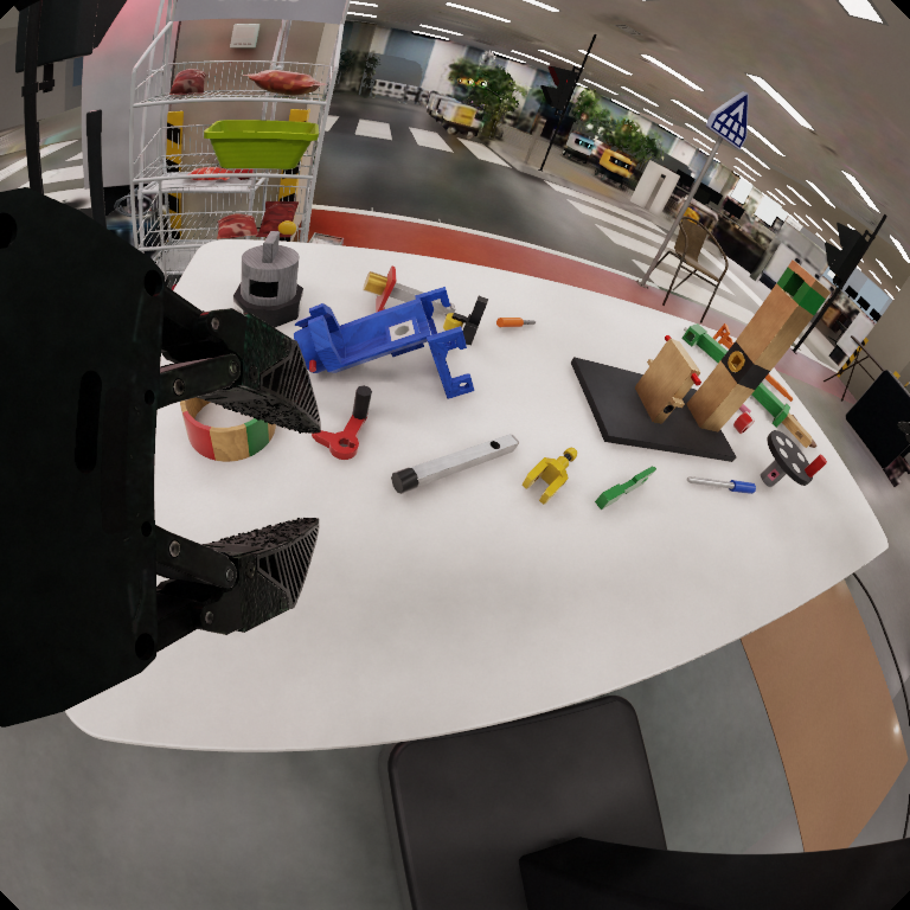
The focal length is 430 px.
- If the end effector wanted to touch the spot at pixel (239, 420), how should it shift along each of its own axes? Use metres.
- left: 0.119 m, up: 0.046 m, forward: 0.108 m
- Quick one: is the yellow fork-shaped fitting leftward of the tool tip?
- no
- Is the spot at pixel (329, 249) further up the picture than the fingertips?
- yes
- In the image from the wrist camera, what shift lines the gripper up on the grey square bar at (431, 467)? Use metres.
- right: 0.036 m, up: 0.008 m
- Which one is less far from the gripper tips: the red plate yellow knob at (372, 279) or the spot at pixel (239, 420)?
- the spot at pixel (239, 420)
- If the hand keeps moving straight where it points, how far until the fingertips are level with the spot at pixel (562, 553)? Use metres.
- 0.153 m
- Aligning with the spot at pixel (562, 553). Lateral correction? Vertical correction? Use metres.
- right: 0.137 m, down: 0.060 m
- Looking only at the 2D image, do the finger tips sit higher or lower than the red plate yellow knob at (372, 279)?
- lower
